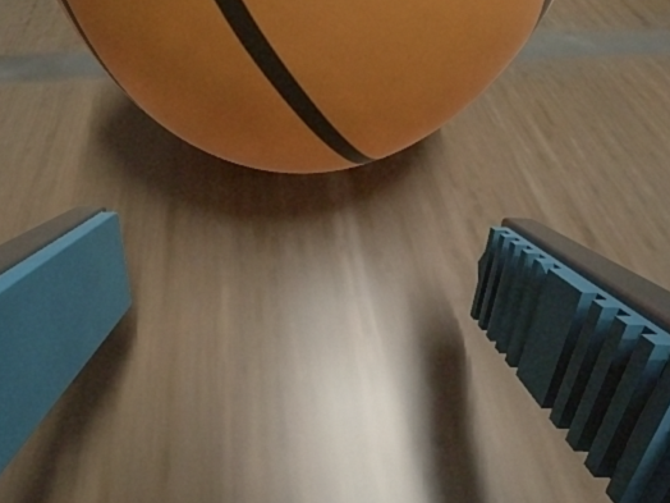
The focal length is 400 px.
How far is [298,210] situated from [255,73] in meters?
0.061

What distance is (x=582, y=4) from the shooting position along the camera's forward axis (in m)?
0.211

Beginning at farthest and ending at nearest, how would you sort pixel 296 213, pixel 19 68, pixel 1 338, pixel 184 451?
pixel 19 68 > pixel 296 213 > pixel 184 451 > pixel 1 338

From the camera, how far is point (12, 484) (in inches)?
3.02

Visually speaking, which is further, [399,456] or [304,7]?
[399,456]

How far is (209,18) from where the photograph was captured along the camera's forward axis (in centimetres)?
6.0

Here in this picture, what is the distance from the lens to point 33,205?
116mm

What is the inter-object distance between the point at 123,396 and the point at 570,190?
0.146 metres

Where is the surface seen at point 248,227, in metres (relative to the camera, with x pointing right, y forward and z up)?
(-0.027, 0.120, 0.007)

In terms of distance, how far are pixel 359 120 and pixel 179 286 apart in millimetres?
65

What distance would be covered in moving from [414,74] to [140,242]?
8.6 centimetres

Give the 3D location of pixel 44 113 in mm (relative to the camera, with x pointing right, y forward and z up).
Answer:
(-108, 139, 51)

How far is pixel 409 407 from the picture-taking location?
97 mm

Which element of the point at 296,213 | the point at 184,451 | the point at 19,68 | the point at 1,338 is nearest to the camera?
the point at 1,338

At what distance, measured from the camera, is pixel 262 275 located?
11.2 centimetres

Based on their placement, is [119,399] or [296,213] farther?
[296,213]

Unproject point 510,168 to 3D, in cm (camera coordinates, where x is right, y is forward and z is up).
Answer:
(5.7, 14.5, 2.8)

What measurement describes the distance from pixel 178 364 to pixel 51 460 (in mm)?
33

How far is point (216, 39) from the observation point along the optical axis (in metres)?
0.063

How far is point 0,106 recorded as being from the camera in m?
0.138

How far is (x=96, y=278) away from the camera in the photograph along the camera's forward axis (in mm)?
68

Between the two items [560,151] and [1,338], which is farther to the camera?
[560,151]

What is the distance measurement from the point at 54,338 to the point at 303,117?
2.20 inches
